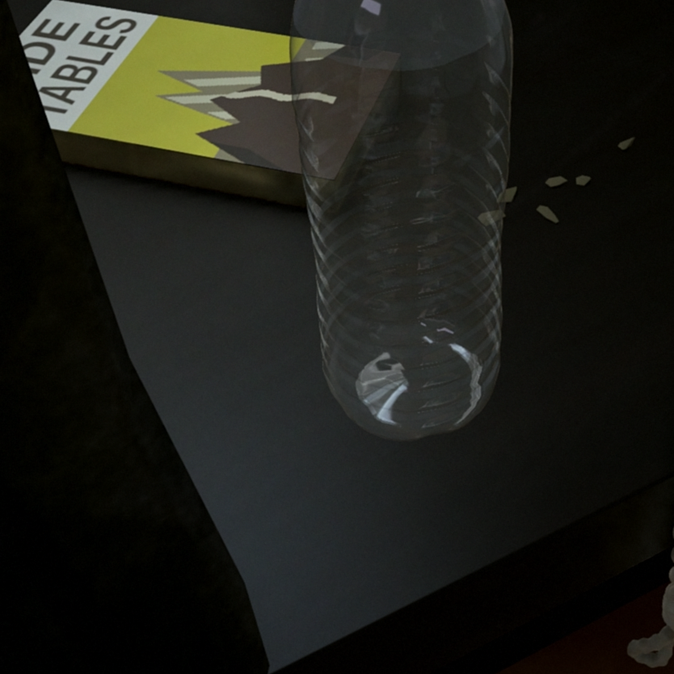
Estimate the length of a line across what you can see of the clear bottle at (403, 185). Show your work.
Real size ≈ 5.9 cm
Edge pixels: (304, 188), (506, 182)
Size in pixels = √((506 - 304)² + (188 - 182)²) = 202 px
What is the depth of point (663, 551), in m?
0.655
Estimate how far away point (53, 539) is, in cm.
21.8
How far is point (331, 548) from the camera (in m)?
0.392
